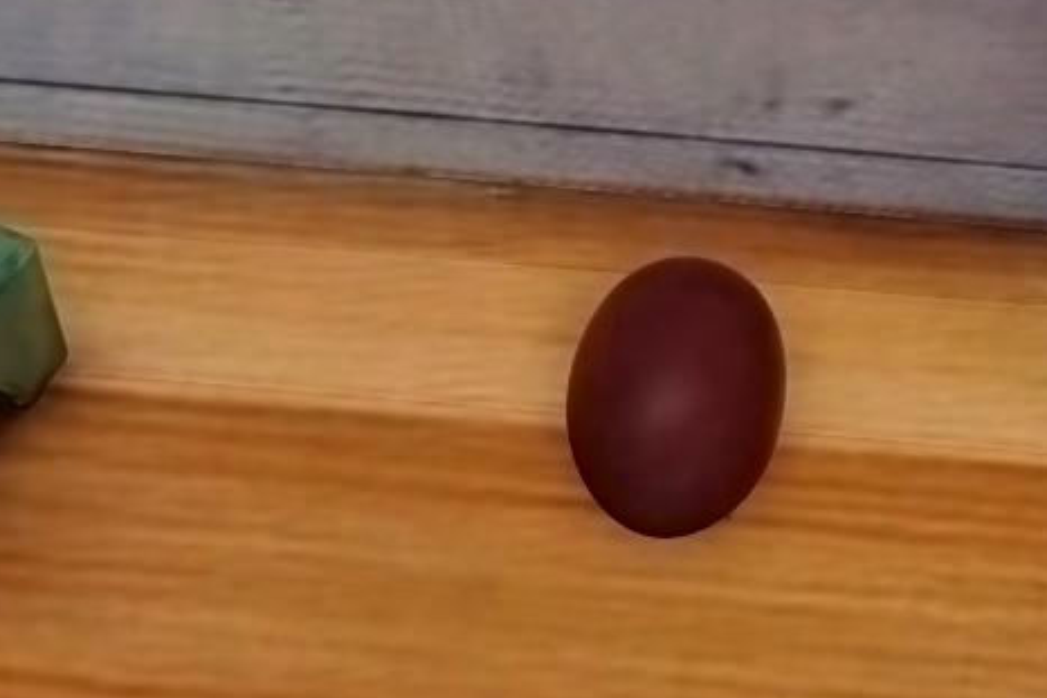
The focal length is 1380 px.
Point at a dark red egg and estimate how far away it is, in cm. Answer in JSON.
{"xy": [686, 441], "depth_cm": 19.3}
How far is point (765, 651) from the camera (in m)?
0.188
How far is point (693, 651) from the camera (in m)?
0.188
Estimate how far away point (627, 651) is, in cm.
18.8
